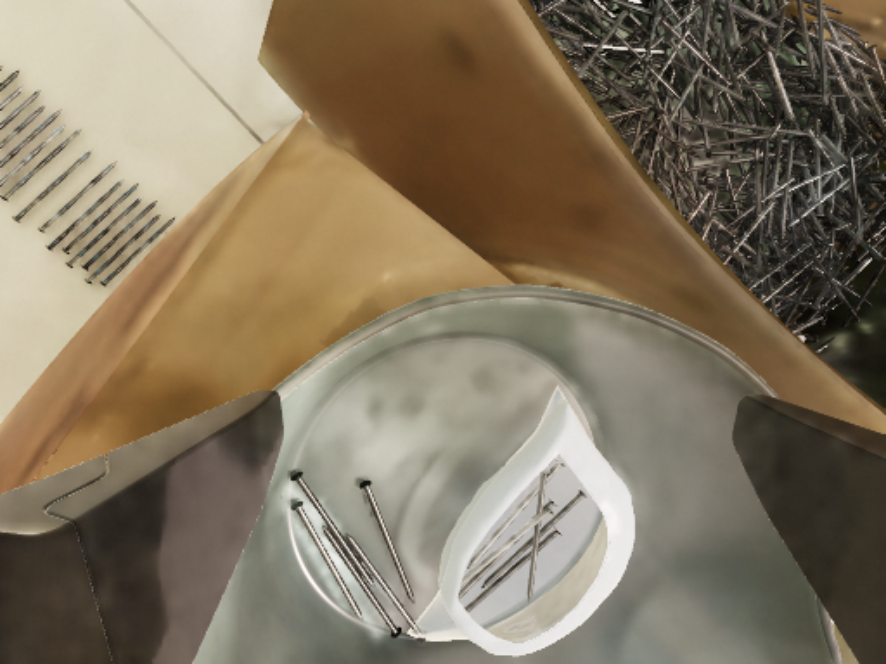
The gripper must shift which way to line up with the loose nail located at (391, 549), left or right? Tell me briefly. left
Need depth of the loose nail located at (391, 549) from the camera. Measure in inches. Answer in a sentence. The depth is 11.1 inches.
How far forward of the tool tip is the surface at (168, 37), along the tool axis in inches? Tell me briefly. The surface at (168, 37): 14.0 inches.
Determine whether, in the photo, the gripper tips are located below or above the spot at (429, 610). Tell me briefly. The gripper tips appear above the spot at (429, 610) in the photo.
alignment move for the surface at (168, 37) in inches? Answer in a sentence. Adjust 8.6 inches to the left and 4.5 inches up.
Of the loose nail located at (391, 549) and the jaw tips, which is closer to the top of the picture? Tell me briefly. The jaw tips are nearer the top of the picture than the loose nail located at (391, 549).
